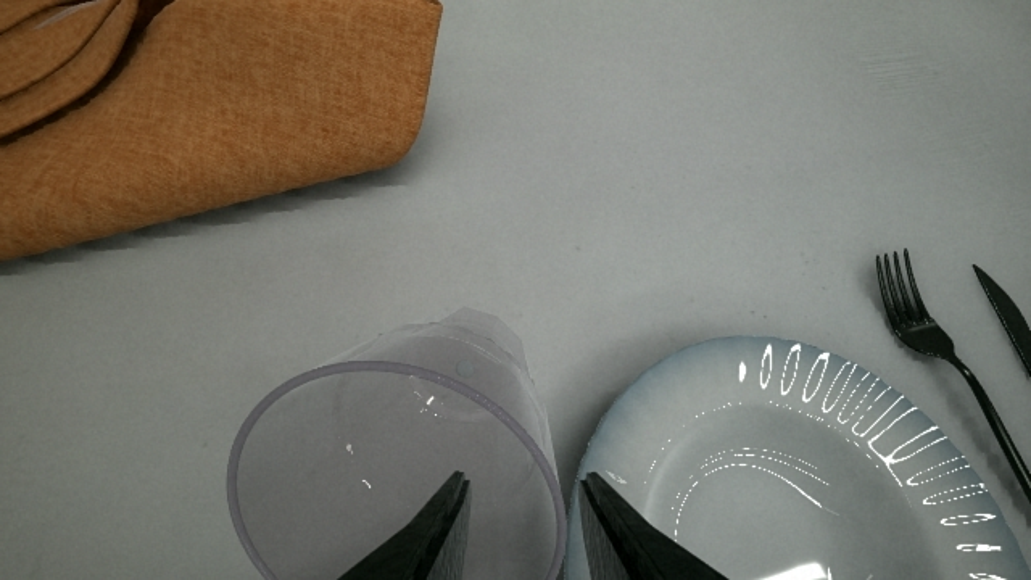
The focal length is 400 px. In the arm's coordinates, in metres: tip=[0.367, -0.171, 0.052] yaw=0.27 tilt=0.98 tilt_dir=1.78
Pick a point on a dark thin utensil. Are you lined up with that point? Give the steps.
Dark thin utensil: at (931, 340)
Spot straight below the gripper: (514, 461)
Offset right in the picture ≈ 0.238 m
Offset up in the picture ≈ 0.062 m
Picture right, in the arm's axes = (cos(yaw), sin(yaw)) = (cos(0.27), sin(0.27)) = (0.964, 0.267)
Picture up, in the arm's axes = (-sin(yaw), cos(yaw)) = (-0.267, 0.964)
Move = offset right × picture right + offset up × picture up = 0.238 × (0.964, 0.267) + 0.062 × (-0.267, 0.964) = (0.213, 0.123) m
New position = tip + move = (0.367, -0.171) + (0.213, 0.123) = (0.580, -0.048) m
Distance to move = √(0.213² + 0.123²) = 0.246 m
Lined up (within 0.02 m)? 0.246 ≥ 0.02, so no
